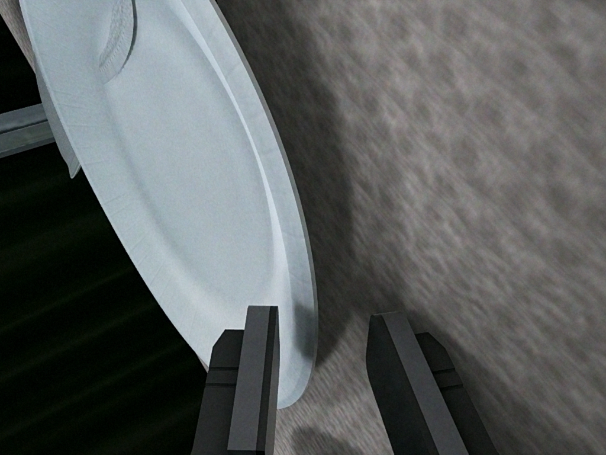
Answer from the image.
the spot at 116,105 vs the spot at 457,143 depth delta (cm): 12
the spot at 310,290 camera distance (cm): 12
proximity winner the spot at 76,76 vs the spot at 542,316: spot at 542,316
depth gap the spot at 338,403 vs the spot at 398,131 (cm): 7
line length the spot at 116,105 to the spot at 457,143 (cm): 16
